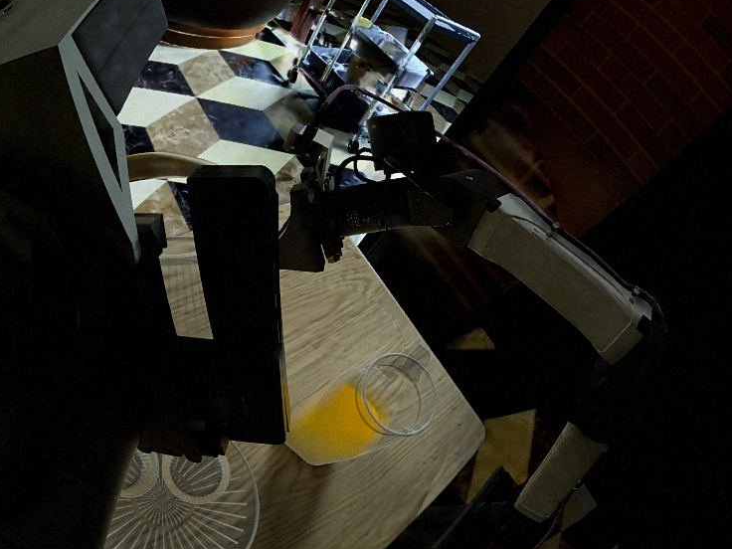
From the viewpoint of this photo, the surface at column 153, row 414 is 0.090 m away.
From the viewpoint of this photo, the surface at column 635, row 399 is 0.238 m away.
From the viewpoint of this photo, the surface at column 554, row 471 is 0.342 m away.
From the viewpoint of this photo, the surface at column 175, row 162 is 0.606 m away.
From the viewpoint of this photo, the surface at column 728, row 221 is 0.847 m away.
From the viewpoint of this photo, the surface at column 662, row 198 is 1.028 m away.
The camera is separated from the surface at column 534, row 306 by 1.598 m.
The 3D distance between the surface at column 534, row 306 and the surface at column 635, row 399 comes to 1.477 m.
